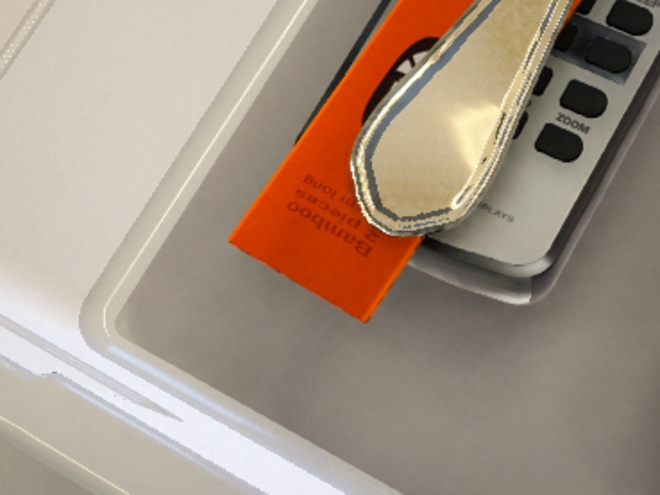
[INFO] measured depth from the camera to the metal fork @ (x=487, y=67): 258 millimeters
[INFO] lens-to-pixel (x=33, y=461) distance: 278 millimeters
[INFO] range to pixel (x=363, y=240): 251 millimeters
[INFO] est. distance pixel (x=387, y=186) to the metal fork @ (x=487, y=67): 27 millimeters
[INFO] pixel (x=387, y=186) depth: 250 millimeters
